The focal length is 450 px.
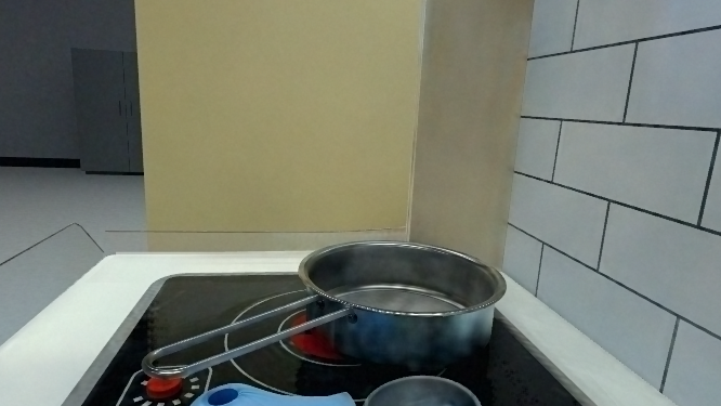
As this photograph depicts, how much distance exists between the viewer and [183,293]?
25.2cm

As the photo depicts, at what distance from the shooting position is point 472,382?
0.181 metres

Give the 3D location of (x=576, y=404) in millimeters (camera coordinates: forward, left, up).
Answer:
(171, -83, -77)

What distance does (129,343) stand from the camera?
0.199 meters

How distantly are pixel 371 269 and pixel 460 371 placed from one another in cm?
9.1

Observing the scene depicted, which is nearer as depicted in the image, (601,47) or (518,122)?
(601,47)

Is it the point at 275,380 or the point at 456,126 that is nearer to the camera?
the point at 275,380

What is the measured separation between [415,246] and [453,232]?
2.37 inches

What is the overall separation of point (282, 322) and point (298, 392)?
0.058 metres

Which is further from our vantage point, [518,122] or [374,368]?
[518,122]

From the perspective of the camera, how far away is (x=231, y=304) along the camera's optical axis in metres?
0.241

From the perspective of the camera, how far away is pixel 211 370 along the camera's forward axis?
18.1 centimetres

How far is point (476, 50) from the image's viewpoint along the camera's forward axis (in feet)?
0.958

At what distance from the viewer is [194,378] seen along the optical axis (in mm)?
176

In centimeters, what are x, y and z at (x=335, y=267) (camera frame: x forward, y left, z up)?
(25.3, 1.4, -3.6)

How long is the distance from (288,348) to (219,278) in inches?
3.71

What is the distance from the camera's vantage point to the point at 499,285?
0.208 metres
